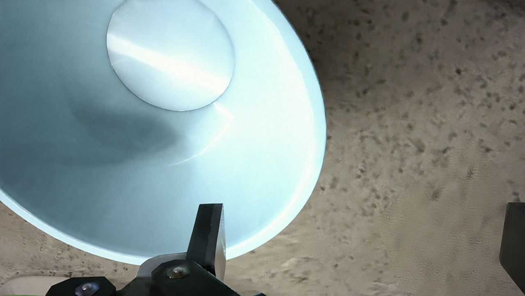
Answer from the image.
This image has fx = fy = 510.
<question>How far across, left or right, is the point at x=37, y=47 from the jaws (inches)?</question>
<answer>left: 6</answer>
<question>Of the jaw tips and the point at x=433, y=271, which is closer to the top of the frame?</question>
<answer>the jaw tips</answer>
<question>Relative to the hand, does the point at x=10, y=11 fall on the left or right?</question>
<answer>left</answer>
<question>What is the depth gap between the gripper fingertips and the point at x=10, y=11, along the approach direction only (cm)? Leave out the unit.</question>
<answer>10</answer>
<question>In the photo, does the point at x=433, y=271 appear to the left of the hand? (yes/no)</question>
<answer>no</answer>
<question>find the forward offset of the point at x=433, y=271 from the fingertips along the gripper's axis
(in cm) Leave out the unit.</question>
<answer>17</answer>
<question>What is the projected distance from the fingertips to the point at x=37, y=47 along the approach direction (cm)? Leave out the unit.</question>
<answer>12</answer>
